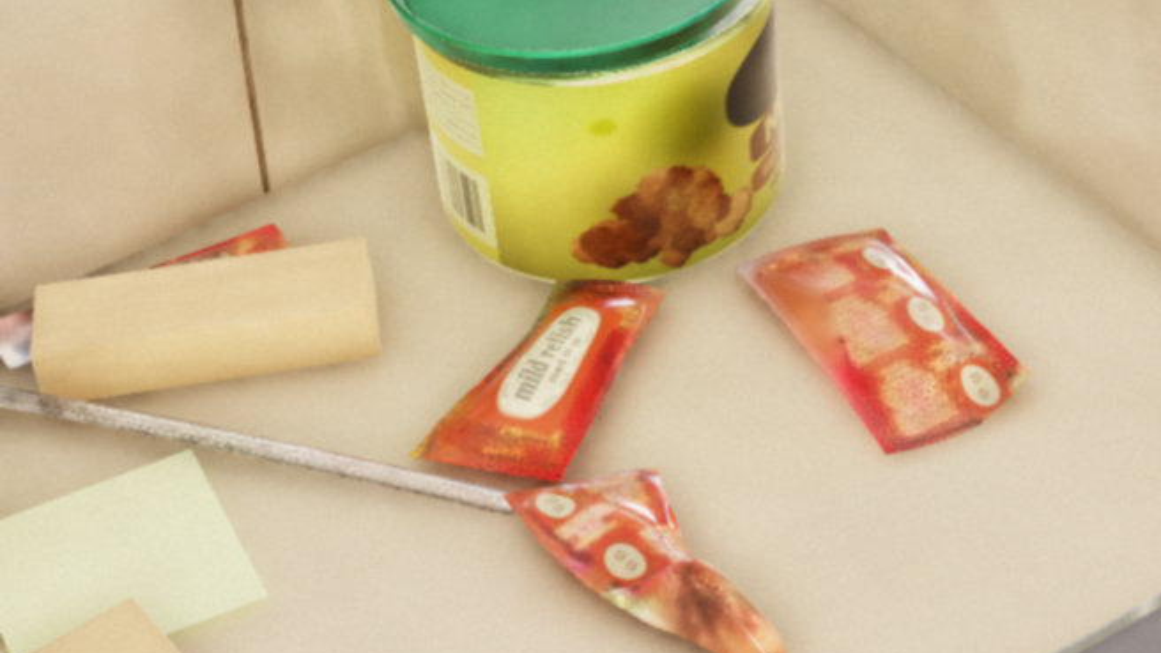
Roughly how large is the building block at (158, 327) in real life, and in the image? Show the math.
Real span ≈ 7.7 cm
Opposite edges: (30, 347), (374, 296)
Span in the image = sqrt((374 - 30)^2 + (347 - 296)^2) = 348 px
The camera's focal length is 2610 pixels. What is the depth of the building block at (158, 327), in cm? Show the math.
Distance from the camera = focal length * real span / span in the image = 2610 * 7.7 / 348 = 57.8 cm
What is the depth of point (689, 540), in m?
0.537
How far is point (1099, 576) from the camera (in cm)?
52.1
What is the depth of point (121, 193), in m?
0.612
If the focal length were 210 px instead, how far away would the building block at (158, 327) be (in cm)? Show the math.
Distance from the camera = focal length * real span / span in the image = 210 * 7.7 / 348 = 4.6 cm
